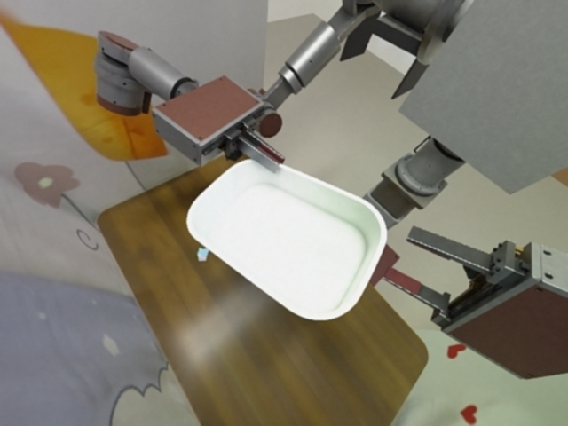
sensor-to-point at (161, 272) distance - 25 in
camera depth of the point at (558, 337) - 7 in
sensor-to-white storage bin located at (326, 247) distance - 12 in
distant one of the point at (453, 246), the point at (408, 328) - The point at (408, 328)
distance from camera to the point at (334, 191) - 11 in
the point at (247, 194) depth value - 15 in
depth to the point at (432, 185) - 23 in
